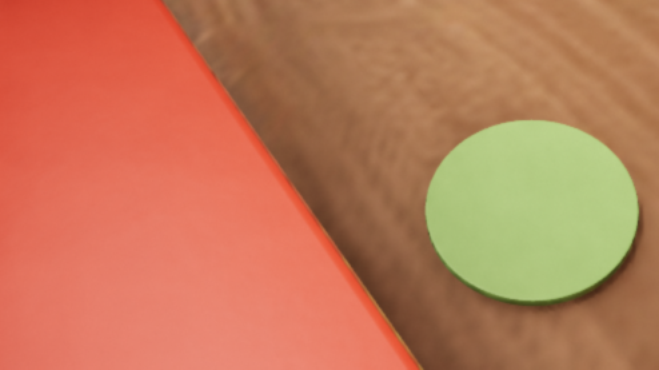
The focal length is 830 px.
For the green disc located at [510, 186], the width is 0.04 meters.
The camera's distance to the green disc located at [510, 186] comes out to 0.17 meters.
